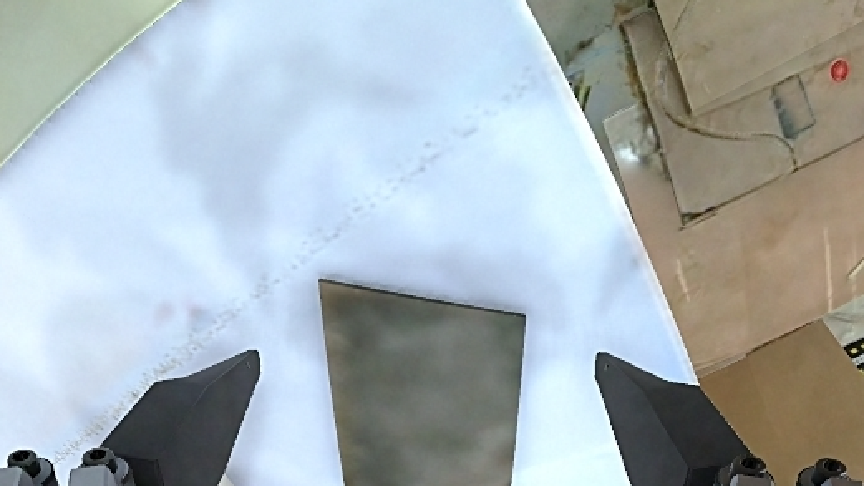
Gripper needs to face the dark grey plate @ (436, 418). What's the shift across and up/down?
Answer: 0.2 centimetres to the right and 2.5 centimetres down
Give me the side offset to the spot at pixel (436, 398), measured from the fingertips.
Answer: 0.2 centimetres to the right
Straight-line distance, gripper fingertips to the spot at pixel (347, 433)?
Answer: 4.4 centimetres
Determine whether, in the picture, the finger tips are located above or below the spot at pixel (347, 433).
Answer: above
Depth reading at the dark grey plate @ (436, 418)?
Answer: 16.0 centimetres
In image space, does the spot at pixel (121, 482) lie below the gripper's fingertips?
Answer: yes
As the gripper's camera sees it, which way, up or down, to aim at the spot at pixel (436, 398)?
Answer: down
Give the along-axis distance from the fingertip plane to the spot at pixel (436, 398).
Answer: 1.0 centimetres
